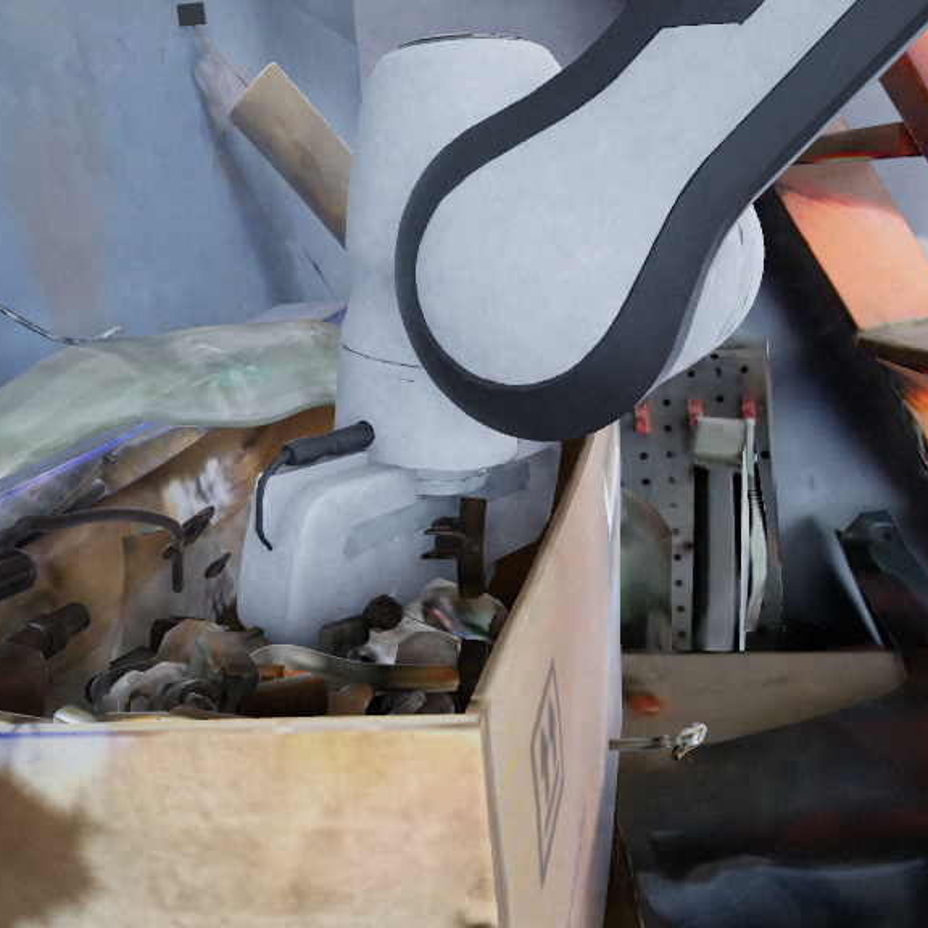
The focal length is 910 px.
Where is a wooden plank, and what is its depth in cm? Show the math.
Pixel: (324, 161)
Endpoints: (256, 149), (309, 102)
Size in the image = √((309 − 256)² + (149 − 102)²) = 71 px
True size ≈ 6.0 cm
Depth = focal length × true size ÷ size in the image = 910 × 6.0 ÷ 71 = 76.9 cm
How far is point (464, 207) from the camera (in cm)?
26.3
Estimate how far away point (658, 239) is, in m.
0.249
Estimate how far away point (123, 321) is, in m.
0.654
